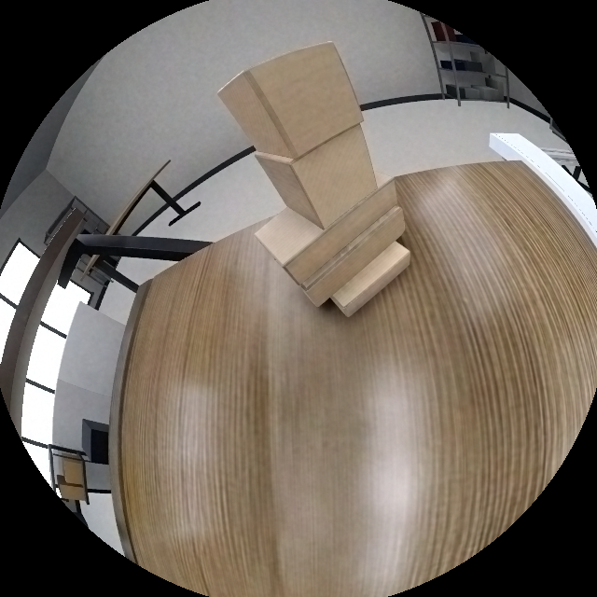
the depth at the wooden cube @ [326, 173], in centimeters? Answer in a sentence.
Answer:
The distance from the camera to the wooden cube @ [326, 173] is 5.9 centimetres.
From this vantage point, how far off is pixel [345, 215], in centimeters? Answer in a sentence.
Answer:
The distance from the camera to pixel [345, 215] comes out to 7.5 centimetres.
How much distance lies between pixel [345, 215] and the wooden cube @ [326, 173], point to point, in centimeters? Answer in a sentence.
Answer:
Measured point to point, pixel [345, 215] and the wooden cube @ [326, 173] are 2.0 centimetres apart.
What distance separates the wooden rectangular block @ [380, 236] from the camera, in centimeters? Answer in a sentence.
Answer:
From the lens, the wooden rectangular block @ [380, 236] is about 8.8 centimetres away.
